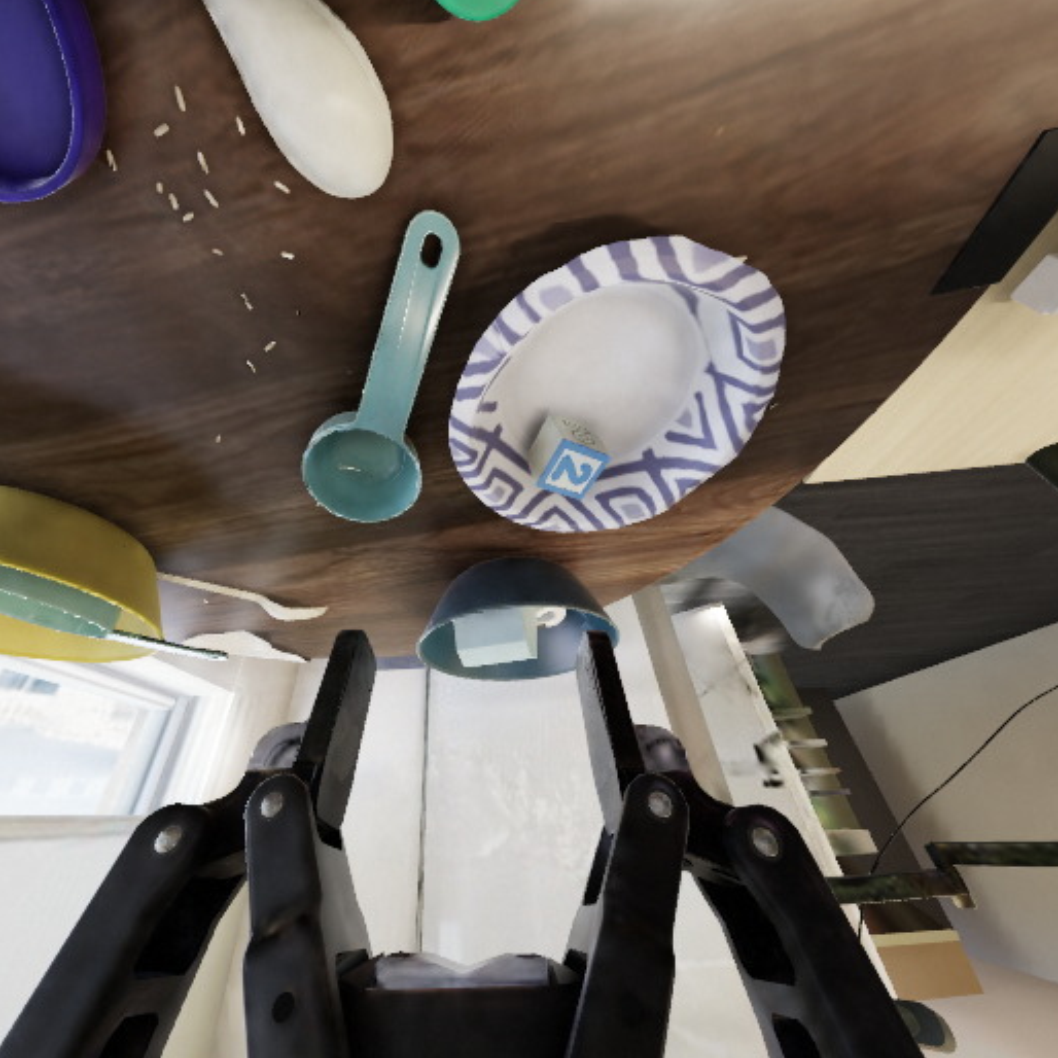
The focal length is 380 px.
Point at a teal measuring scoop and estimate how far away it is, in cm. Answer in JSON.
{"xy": [385, 470], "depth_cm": 23.5}
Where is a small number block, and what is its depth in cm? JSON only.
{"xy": [575, 470], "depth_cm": 20.3}
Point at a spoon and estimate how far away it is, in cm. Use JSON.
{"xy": [350, 157], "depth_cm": 12.1}
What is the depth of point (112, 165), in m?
0.126
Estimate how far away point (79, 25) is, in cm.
10.1
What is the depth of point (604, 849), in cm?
9.1
